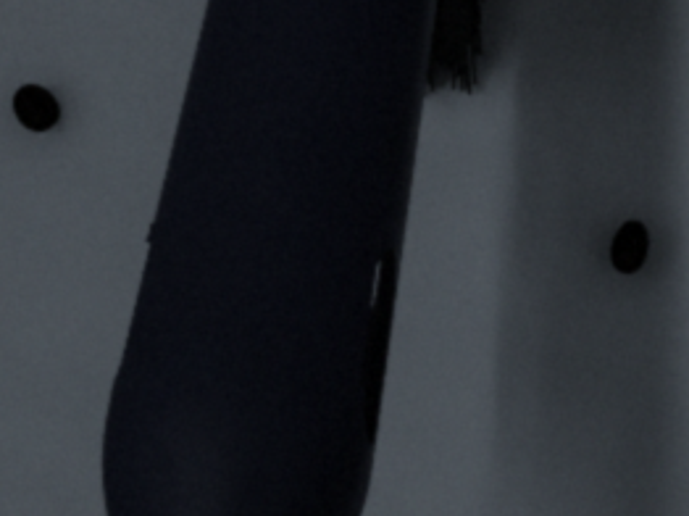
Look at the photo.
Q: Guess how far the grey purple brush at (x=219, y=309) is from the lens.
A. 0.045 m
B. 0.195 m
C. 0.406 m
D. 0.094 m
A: B.
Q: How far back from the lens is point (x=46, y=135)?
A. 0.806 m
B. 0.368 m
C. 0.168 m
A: B.
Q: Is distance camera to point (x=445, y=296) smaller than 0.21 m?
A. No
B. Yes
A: A.
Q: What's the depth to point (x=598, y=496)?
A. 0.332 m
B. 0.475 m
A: A.
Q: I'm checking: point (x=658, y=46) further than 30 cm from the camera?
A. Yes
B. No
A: A.
